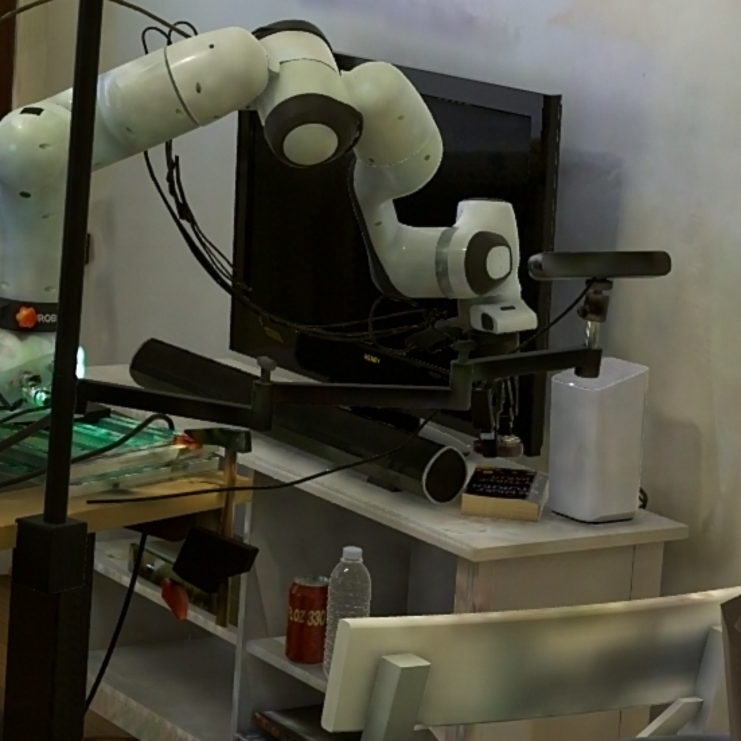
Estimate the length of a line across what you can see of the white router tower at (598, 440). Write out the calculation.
Physical size ≈ 12.6 cm
Opposite edges: (550, 437), (642, 444)
Size in the image = √((642 - 550)² + (444 - 437)²) = 92 px
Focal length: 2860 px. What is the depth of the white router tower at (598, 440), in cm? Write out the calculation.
Distance = focal length × physical size / size in the image = 2860 × 12.6 / 92 = 391.7 cm
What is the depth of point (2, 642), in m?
5.422
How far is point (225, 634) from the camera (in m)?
4.321
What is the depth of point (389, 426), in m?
4.026
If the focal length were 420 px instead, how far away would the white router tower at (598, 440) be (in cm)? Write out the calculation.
Distance = focal length × physical size / size in the image = 420 × 12.6 / 92 = 57.5 cm
